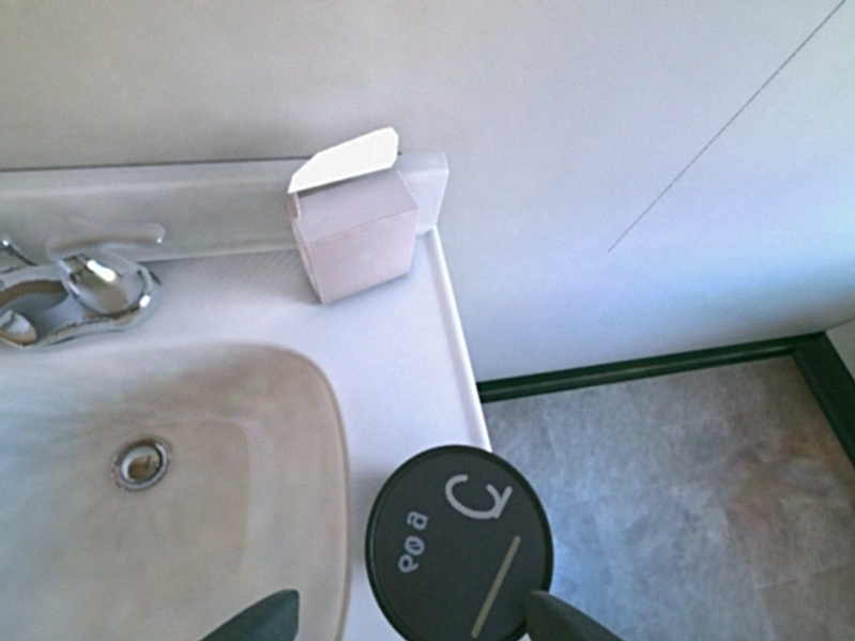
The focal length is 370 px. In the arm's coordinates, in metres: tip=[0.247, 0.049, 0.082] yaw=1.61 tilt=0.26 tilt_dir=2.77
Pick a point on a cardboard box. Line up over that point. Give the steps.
Cardboard box: at (350, 260)
Spot straight below the gripper: (410, 606)
Offset right in the image ≈ -0.037 m
Offset up in the image ≈ 0.198 m
Image right, in the arm's axes = (cos(yaw), sin(yaw)) = (cos(1.61), sin(1.61)) = (-0.039, 0.999)
Image up, in the arm's axes = (-sin(yaw), cos(yaw)) = (-0.999, -0.039)
Move = offset right × image right + offset up × image up = -0.037 × (-0.039, 0.999) + 0.198 × (-0.999, -0.039) = (-0.196, -0.045) m
Target = tip + move = (0.247, 0.049) + (-0.196, -0.045) = (0.051, 0.004) m
Length of the move = √((-0.196)² + (-0.045)²) = 0.201 m
Lined up to begin with (within 0.02 m)? 0.201 ≥ 0.02, so no
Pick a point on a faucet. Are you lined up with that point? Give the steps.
Faucet: at (8, 305)
Spot straight below the gripper: (410, 606)
Offset right in the image ≈ -0.249 m
Offset up in the image ≈ 0.149 m
Image right, in the arm's axes = (cos(yaw), sin(yaw)) = (cos(1.61), sin(1.61)) = (-0.039, 0.999)
Image up, in the arm's axes = (-sin(yaw), cos(yaw)) = (-0.999, -0.039)
Move = offset right × image right + offset up × image up = -0.249 × (-0.039, 0.999) + 0.149 × (-0.999, -0.039) = (-0.139, -0.255) m
Target = tip + move = (0.247, 0.049) + (-0.139, -0.255) = (0.108, -0.206) m
Length of the move = √((-0.139)² + (-0.255)²) = 0.290 m
Lined up (within 0.02 m)? 0.290 ≥ 0.02, so no
